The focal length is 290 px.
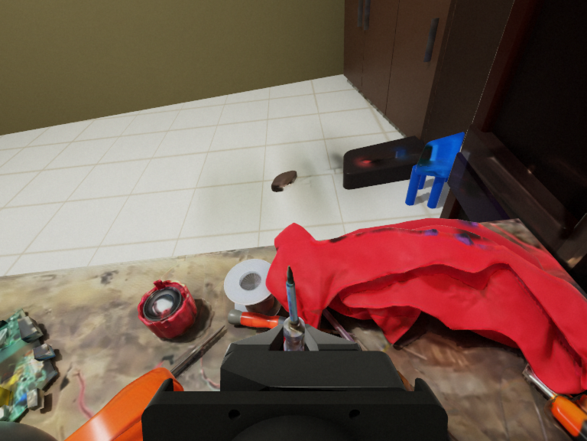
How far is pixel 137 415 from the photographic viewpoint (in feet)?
0.499

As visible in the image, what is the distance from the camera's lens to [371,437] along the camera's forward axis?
97 mm

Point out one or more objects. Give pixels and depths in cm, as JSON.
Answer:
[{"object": "small red cylinder", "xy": [170, 302], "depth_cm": 28.4}, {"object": "clear handled screwdriver", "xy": [292, 330], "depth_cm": 18.5}, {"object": "red cloth", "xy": [514, 287], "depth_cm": 24.2}]

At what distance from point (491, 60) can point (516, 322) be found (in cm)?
127.2

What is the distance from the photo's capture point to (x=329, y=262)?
27.1cm

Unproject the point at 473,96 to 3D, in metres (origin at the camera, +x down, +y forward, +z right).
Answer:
(-0.519, 1.205, 0.753)

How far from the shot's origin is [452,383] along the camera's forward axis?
24.2cm

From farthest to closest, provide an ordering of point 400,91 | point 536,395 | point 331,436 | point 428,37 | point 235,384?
point 400,91, point 428,37, point 536,395, point 235,384, point 331,436

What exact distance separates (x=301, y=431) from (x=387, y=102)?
5.550 ft

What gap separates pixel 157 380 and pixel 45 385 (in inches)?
7.54

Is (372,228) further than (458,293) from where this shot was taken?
Yes

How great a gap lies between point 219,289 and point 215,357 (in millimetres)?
78

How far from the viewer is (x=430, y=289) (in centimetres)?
25.7

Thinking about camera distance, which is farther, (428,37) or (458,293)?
(428,37)

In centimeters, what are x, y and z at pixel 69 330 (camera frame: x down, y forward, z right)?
(12.0, 31.5, -24.5)

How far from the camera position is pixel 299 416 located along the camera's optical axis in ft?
0.312

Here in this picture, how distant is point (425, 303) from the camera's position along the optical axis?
249mm

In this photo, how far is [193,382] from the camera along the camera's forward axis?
26.4cm
